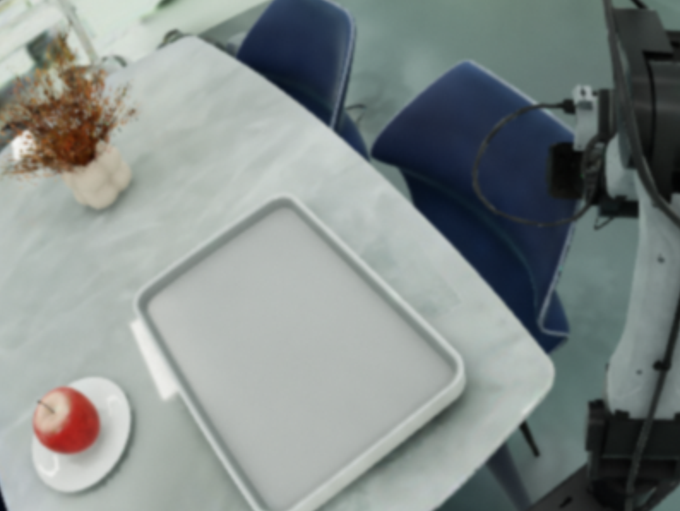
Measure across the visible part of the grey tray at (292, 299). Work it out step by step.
True size ≈ 26.9 cm
Opposite edges: (197, 423), (381, 279)
Size in pixels = √((381 - 197)² + (423 - 279)²) = 234 px
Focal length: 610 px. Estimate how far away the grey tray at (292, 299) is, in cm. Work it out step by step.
Distance from the camera = focal length × true size / size in pixels = 610 × 26.9 / 234 = 70.1 cm
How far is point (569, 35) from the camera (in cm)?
225.2
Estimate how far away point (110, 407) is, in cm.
69.8
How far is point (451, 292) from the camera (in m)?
0.727
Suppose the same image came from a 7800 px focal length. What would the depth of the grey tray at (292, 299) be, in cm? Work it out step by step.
Distance from the camera = focal length × true size / size in pixels = 7800 × 26.9 / 234 = 896.7 cm
